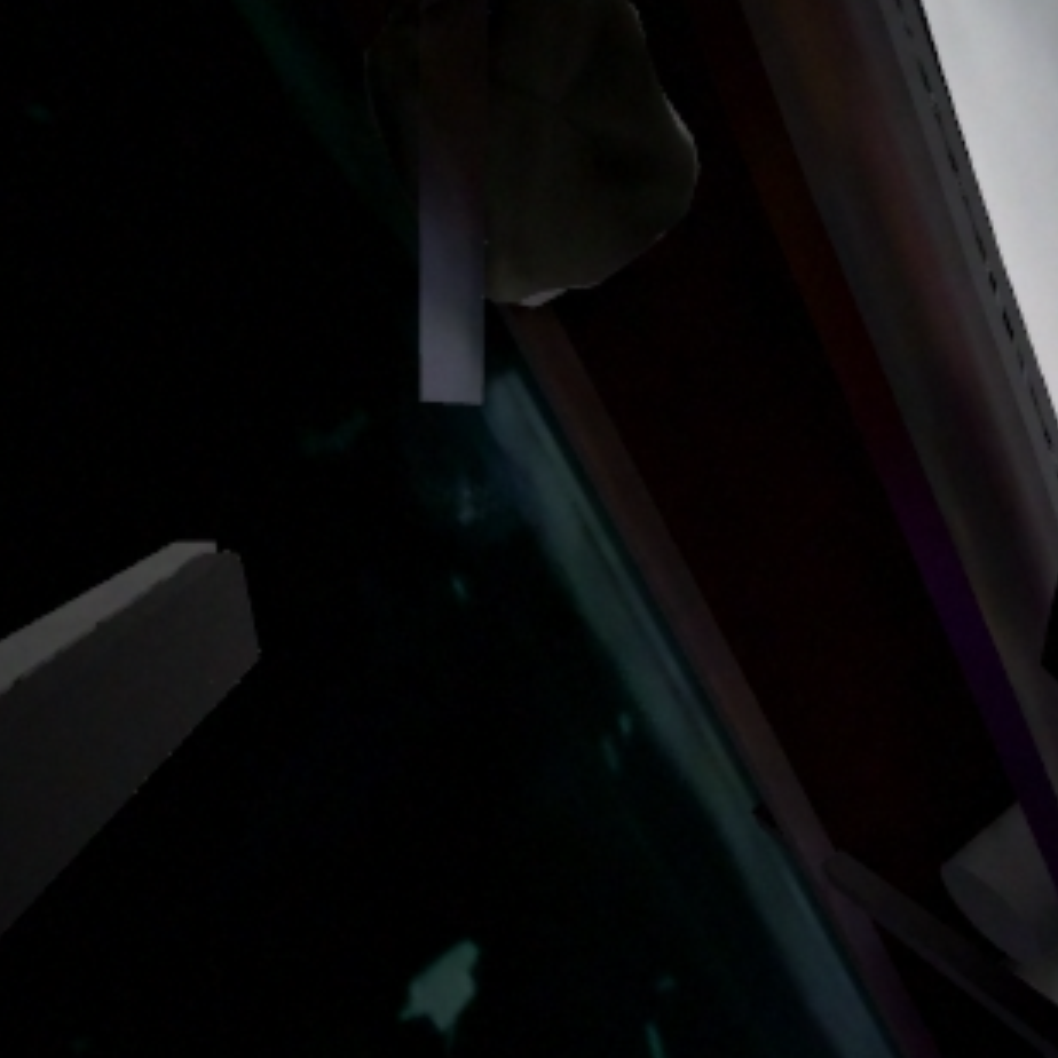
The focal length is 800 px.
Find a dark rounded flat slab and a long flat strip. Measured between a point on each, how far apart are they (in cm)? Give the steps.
Dark rounded flat slab: at (585, 60), depth ≈ 78.6 cm
Long flat strip: at (444, 80), depth ≈ 73.4 cm
Offset across the image ≈ 13.8 cm
Depth offset = 78.6 - 73.4 = 5.2 cm
Distance = sqrt(offset across the image^2 + depth offset^2) = sqrt(13.8^2 + 5.2^2) = 14.7 cm
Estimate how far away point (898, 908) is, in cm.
106.6
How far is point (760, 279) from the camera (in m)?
1.02
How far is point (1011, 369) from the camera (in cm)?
35.5
